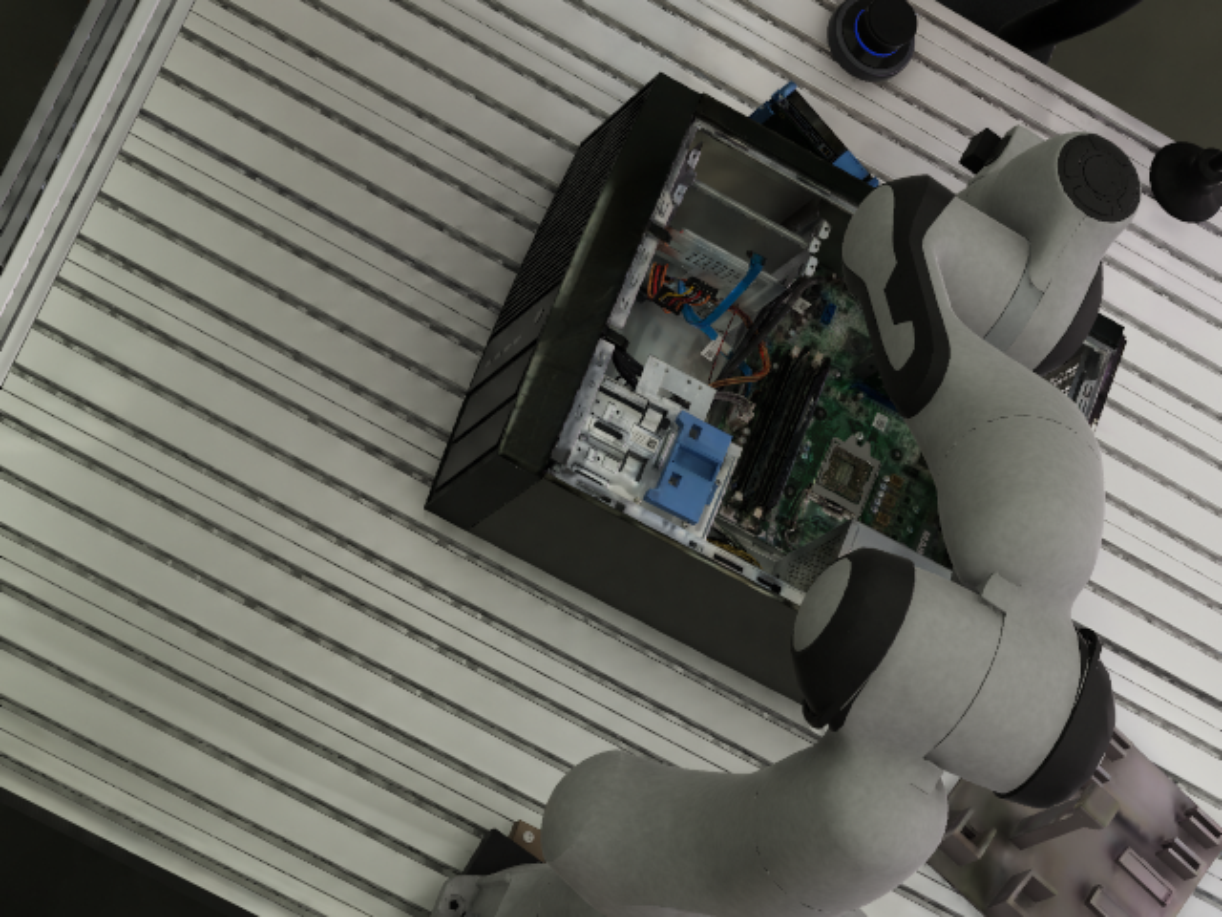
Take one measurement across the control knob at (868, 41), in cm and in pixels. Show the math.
True size: about 7.5 cm
Endpoints: (828, 41), (914, 41)
Apparent size = 914 - 828 = 86 px
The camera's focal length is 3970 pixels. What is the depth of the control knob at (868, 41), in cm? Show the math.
Depth = focal length * true size / apparent size = 3970 * 7.5 / 86 = 346.2 cm
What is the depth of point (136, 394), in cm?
310.9
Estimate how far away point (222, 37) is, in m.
3.21
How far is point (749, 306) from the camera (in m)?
3.23
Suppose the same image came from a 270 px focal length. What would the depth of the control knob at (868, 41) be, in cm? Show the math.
Depth = focal length * true size / apparent size = 270 * 7.5 / 86 = 23.5 cm
